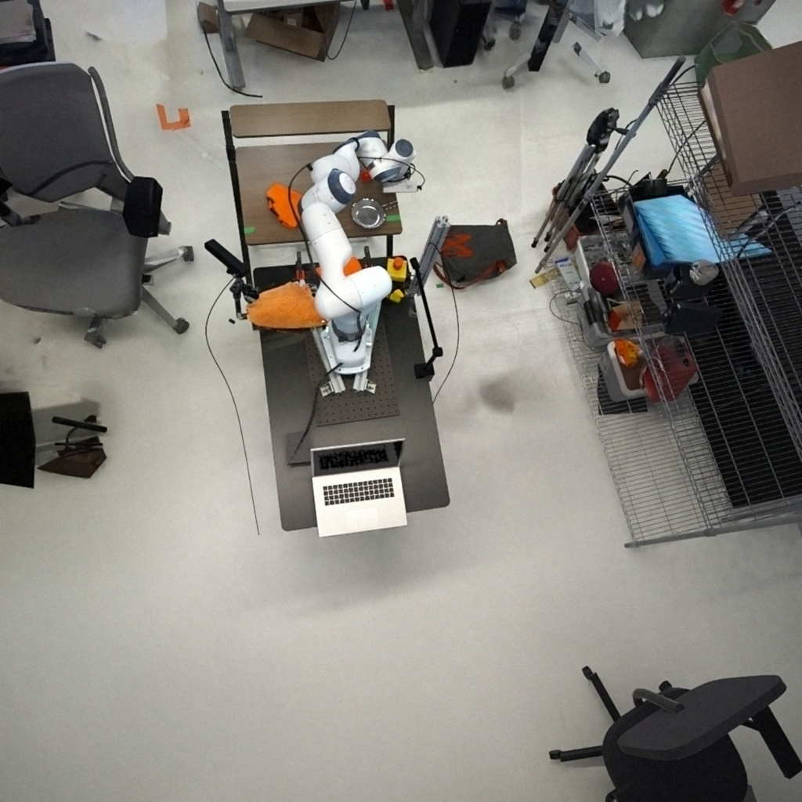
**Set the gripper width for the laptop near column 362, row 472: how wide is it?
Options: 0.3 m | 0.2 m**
0.3 m

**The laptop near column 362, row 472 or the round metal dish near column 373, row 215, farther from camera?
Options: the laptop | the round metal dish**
the round metal dish

